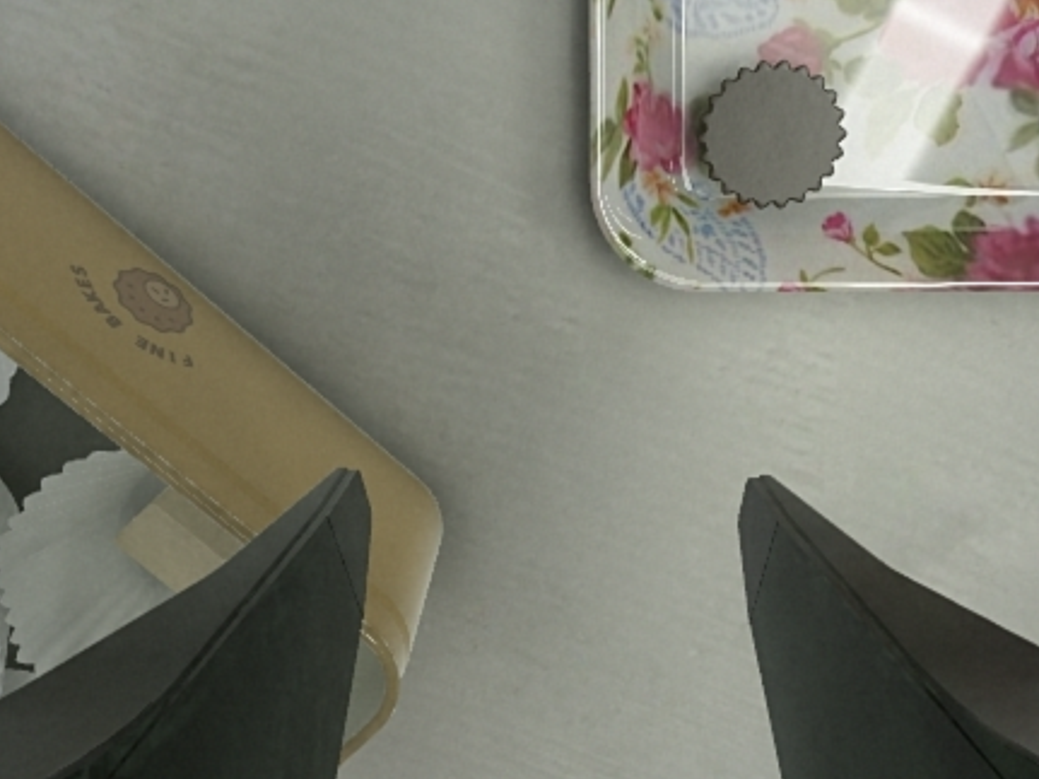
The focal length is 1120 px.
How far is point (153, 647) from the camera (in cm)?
8.7
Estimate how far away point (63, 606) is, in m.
0.249
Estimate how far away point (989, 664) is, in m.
0.082
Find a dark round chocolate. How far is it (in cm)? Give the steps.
Pixel: (775, 157)
Endpoints: (726, 79), (818, 190)
Size in pixels = √((818 - 726)² + (190 - 79)²) = 144 px
Physical size ≈ 2.9 cm
Depth = focal length · physical size / size in pixels = 1120 · 2.9 / 144 = 22.6 cm
